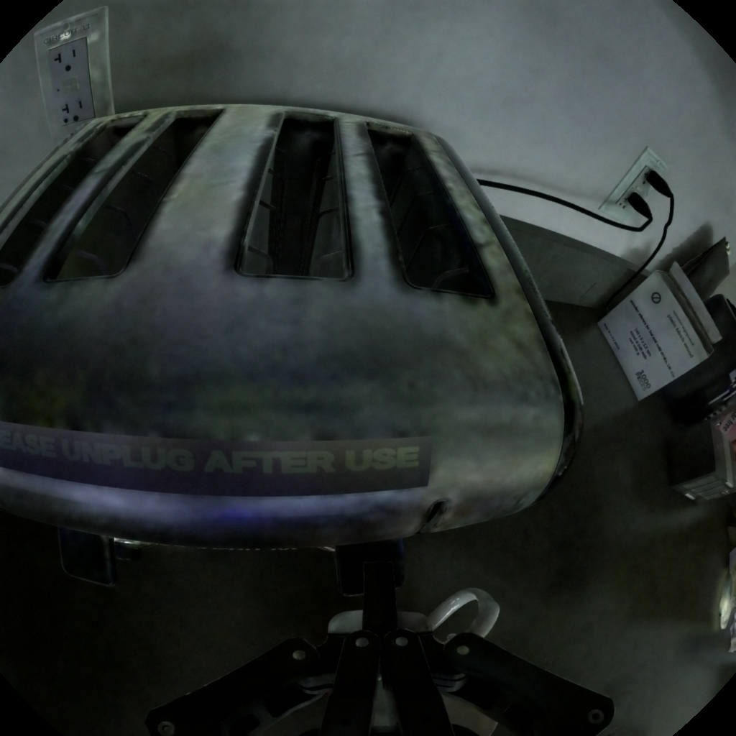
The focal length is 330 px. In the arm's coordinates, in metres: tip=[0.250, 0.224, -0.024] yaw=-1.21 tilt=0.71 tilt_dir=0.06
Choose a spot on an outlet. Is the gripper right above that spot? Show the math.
Outlet: at (623, 187)
Going straight down, the gripper lands at: (373, 574)
Offset right in the picture: about 0.278 m
Offset up in the picture: about 0.330 m
Picture right, in the arm's axes = (cos(yaw), sin(yaw)) = (cos(-1.21), sin(-1.21)) = (0.353, -0.936)
Picture up, in the arm's axes = (-sin(yaw), cos(yaw)) = (0.936, 0.353)
Move = offset right * picture right + offset up * picture up = 0.278 * (0.353, -0.936) + 0.330 * (0.936, 0.353) = (0.407, -0.144) m
New position = tip + move = (0.250, 0.224) + (0.407, -0.144) = (0.657, 0.080) m
Length of the move = sqrt(0.407^2 + (-0.144)^2) = 0.432 m
Lined up (within 0.02 m)? 0.432 >= 0.02, so no
